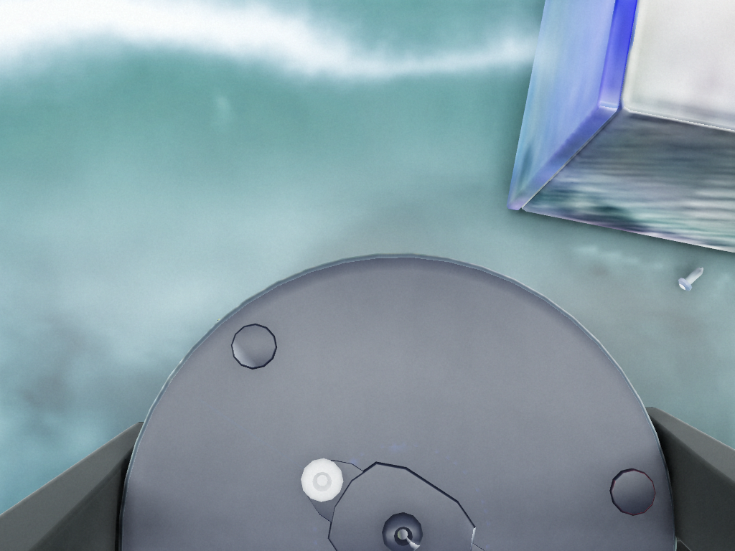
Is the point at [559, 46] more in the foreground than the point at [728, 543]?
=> No
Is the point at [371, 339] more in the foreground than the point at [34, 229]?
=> Yes
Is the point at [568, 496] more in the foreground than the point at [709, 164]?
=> Yes
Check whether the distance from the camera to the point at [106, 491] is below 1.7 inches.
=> No
